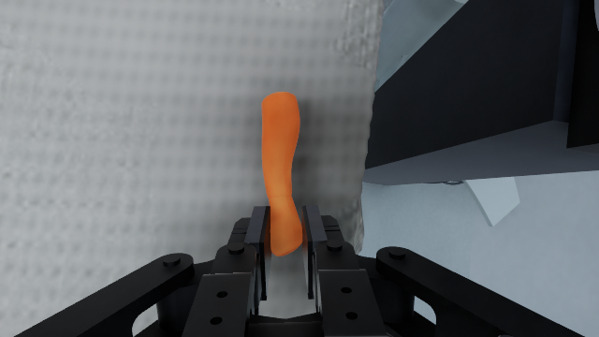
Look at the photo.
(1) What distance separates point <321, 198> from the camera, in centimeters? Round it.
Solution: It's roughly 20 centimeters from the lens.
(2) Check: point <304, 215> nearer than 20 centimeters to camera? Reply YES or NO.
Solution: YES
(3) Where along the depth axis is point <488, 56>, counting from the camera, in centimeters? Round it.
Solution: The depth is 29 centimeters.
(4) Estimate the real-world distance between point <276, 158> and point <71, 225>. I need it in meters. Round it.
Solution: Around 0.12 meters, point to point.
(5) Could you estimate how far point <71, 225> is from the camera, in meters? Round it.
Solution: I'd estimate 0.19 meters.
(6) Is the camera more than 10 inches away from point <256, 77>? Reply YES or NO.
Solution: NO
